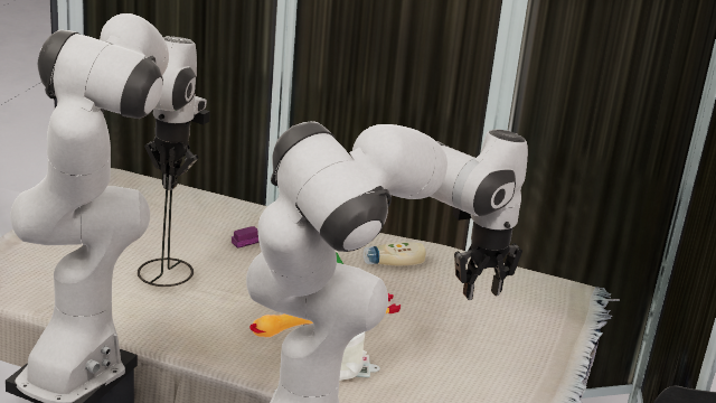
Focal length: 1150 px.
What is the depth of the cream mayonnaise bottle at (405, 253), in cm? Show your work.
Actual span ≈ 12.6 cm
Opposite edges: (375, 253), (426, 253)
Apparent span = 426 − 375 = 51 px
Distance = focal length × actual span ÷ apparent span = 1150 × 12.6 ÷ 51 = 284.1 cm
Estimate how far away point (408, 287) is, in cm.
274.5
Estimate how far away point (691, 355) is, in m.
2.97
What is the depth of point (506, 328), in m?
2.62
